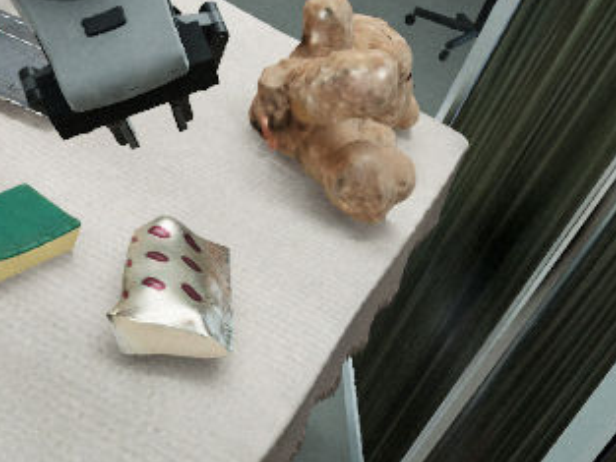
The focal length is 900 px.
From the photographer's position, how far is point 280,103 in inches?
40.47

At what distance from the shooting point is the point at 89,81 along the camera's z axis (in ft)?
1.459

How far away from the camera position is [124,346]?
2.199 feet

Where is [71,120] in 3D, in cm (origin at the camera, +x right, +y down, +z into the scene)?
(-12.3, -5.7, 47.5)

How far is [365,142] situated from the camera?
961mm

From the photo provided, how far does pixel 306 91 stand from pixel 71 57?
50.9 centimetres

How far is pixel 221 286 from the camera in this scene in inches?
29.25

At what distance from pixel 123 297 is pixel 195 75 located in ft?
0.833

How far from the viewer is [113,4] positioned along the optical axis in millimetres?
449

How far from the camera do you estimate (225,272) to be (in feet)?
2.514

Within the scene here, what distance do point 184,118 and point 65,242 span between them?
173mm

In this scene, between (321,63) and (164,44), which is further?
(321,63)

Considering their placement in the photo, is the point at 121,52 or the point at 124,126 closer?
the point at 121,52

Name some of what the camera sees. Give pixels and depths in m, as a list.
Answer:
- snack package [189, 313]: 0.676 m

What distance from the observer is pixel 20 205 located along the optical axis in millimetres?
731

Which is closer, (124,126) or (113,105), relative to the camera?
(113,105)

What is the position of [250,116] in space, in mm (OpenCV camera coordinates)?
(-68, -135, 1086)

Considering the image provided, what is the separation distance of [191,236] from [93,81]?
33.2 cm
